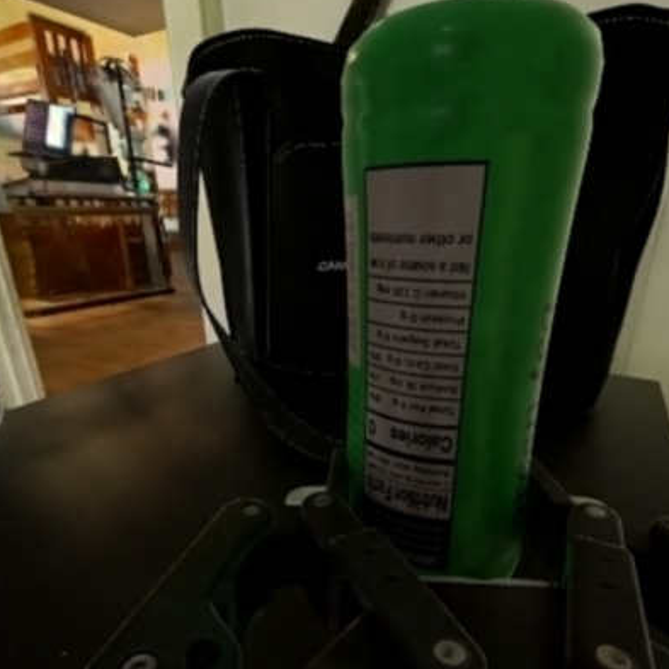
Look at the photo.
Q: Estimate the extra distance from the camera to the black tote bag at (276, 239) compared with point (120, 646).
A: About 349 mm further away.
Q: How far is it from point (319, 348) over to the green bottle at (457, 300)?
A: Close to 307 mm.
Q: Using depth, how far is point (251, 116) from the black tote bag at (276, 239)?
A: Just about 99 mm.
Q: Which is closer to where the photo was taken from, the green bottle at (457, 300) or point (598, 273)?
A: The green bottle at (457, 300) is closest.
